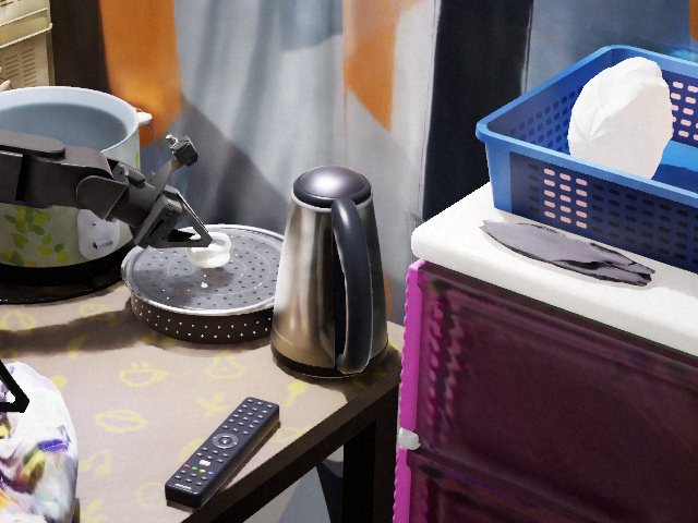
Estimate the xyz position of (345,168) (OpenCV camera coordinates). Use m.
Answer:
(-0.005, -0.110, 1.941)

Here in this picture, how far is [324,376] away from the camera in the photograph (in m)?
1.980

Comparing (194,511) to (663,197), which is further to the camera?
(194,511)

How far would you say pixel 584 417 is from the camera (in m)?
1.509

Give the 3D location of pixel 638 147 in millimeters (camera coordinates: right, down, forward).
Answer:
(282, -111, 1597)

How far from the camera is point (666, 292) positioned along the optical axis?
4.772 feet

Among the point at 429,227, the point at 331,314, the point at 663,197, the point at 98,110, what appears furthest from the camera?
the point at 98,110

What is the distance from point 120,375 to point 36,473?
0.305m

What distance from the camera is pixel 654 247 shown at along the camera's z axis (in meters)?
1.498

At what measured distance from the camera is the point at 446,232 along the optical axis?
154.6 centimetres

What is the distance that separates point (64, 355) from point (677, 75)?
2.700ft

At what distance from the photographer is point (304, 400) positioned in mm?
1951

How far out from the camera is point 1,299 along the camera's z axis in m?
2.145

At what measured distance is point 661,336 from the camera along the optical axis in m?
1.418

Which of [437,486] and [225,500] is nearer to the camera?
[437,486]

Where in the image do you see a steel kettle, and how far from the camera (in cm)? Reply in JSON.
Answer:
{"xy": [320, 323], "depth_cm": 195.2}

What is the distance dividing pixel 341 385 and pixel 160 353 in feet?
0.768

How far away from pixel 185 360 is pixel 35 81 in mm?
564

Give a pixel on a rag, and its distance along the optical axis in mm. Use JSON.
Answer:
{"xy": [562, 245], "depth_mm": 1494}

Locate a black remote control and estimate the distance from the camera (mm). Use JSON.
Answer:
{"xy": [205, 469], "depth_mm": 1788}
